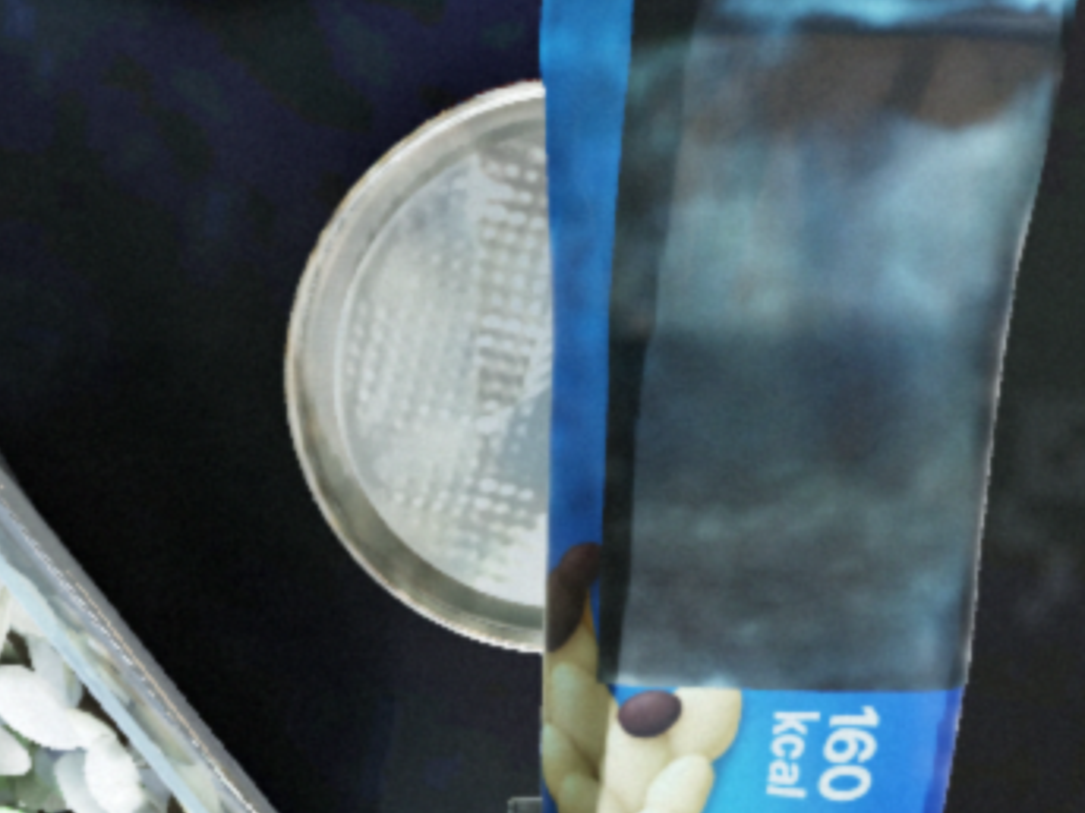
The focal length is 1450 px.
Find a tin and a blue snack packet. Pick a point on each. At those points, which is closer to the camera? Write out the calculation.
Tin: pixel (348, 508), depth ≈ 22.4 cm
Blue snack packet: pixel (695, 593), depth ≈ 14.1 cm
Depths: 14.1 < 22.4
Closer to the camera: blue snack packet
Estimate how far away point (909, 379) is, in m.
0.133
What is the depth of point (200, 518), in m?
0.287
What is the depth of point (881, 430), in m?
0.135
